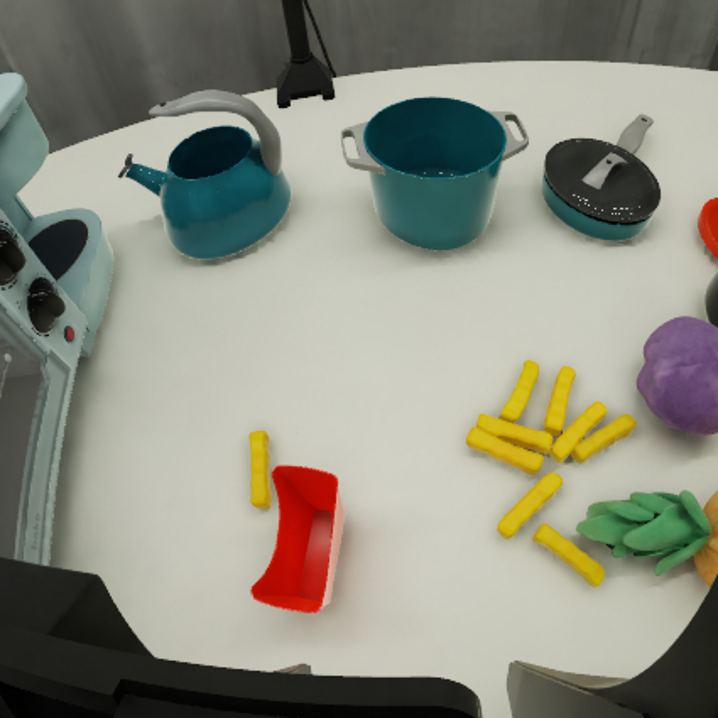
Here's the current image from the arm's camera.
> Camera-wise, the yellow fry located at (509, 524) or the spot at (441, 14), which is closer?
The yellow fry located at (509, 524)
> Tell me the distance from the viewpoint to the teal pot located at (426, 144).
Approximately 450 mm
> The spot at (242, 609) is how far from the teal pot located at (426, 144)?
Approximately 407 mm
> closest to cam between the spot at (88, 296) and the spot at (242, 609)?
The spot at (242, 609)
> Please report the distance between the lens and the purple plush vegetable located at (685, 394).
Approximately 283 mm
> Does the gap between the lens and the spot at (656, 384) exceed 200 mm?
Yes
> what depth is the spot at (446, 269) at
Approximately 415 mm
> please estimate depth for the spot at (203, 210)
Approximately 405 mm
